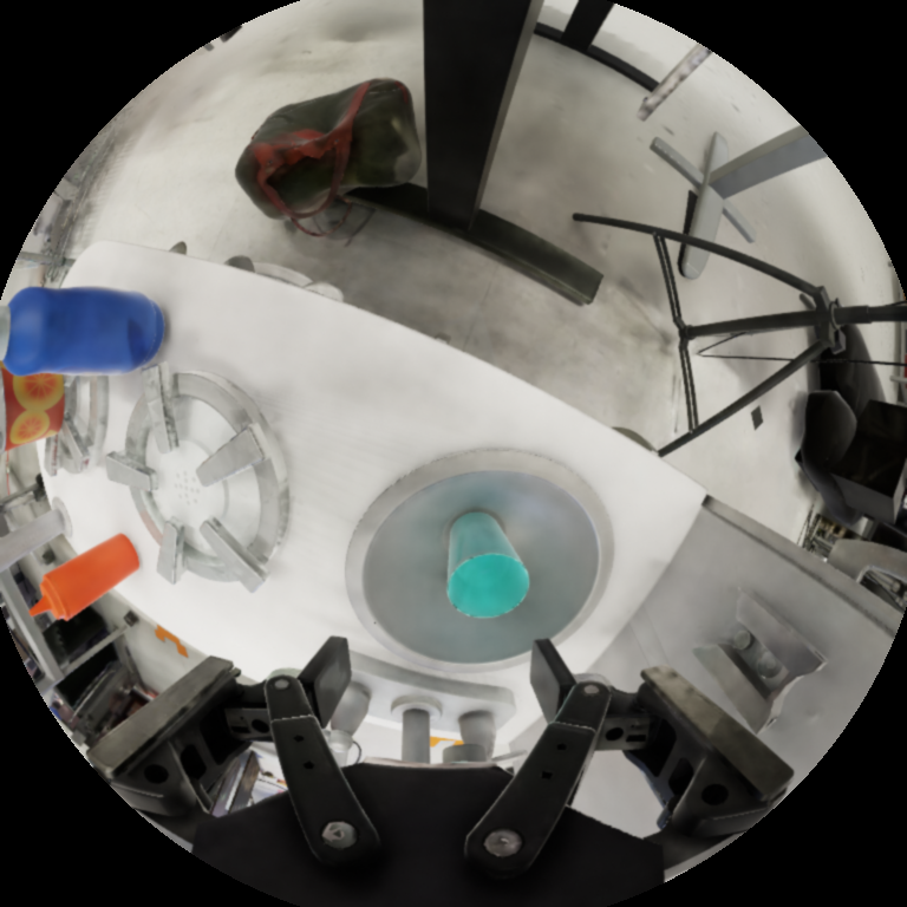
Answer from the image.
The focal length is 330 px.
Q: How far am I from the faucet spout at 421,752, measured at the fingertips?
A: I estimate 10.9 centimetres.
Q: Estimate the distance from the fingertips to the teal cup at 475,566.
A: 11.0 centimetres from the fingertips.
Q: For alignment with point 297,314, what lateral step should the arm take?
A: I'd say 7.2 centimetres left.
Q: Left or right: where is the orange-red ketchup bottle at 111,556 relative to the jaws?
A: Easy: left.
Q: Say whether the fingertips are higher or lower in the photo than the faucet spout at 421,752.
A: The fingertips are higher in the photo.
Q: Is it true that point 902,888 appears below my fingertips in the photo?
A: Yes.
